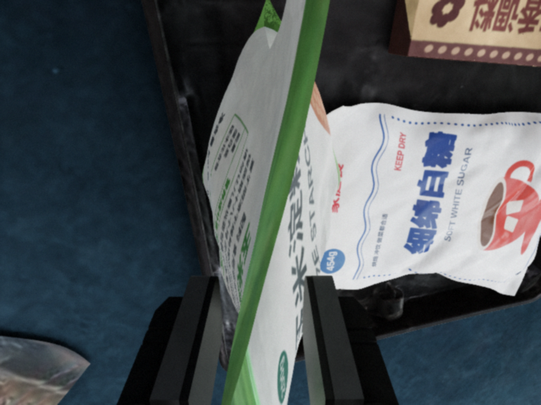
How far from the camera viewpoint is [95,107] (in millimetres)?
214

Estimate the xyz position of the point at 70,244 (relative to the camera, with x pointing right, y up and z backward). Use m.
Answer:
(-0.130, -0.027, -0.246)

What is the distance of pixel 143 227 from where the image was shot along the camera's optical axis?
0.253 meters

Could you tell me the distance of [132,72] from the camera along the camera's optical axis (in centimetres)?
21.1

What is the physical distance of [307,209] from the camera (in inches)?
5.32

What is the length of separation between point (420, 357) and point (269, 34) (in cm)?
35.5

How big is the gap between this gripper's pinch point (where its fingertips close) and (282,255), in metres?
0.026

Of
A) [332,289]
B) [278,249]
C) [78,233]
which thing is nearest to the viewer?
[332,289]

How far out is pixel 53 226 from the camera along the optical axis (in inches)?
9.40

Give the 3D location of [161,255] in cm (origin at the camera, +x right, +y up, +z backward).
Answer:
(-7.6, -3.7, -26.5)

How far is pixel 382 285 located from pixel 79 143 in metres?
0.249

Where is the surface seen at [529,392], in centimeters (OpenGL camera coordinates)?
(31.3, -23.0, -46.0)

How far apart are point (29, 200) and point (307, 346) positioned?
20.8 centimetres

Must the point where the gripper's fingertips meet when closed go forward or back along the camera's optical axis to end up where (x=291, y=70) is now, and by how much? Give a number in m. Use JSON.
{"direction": "back", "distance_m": 0.033}

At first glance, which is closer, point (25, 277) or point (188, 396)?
point (188, 396)

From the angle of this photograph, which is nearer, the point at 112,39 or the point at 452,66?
the point at 112,39

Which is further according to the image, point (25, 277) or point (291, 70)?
point (25, 277)

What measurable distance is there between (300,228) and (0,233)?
20.3 cm

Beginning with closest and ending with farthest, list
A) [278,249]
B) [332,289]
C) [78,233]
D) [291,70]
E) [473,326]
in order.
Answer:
[291,70] < [332,289] < [278,249] < [78,233] < [473,326]

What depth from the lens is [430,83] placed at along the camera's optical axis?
25.0 centimetres

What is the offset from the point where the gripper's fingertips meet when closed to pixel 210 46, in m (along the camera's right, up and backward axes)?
(-0.031, 0.116, -0.113)

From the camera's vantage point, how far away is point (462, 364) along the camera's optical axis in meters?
0.403

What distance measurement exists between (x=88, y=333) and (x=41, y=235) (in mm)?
86

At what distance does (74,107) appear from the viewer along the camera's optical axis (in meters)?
0.212

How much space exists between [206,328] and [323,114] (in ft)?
0.355

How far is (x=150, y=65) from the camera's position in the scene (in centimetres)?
21.1

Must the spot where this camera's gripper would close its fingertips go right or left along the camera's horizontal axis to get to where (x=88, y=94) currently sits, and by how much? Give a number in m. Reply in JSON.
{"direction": "left", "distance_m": 0.099}
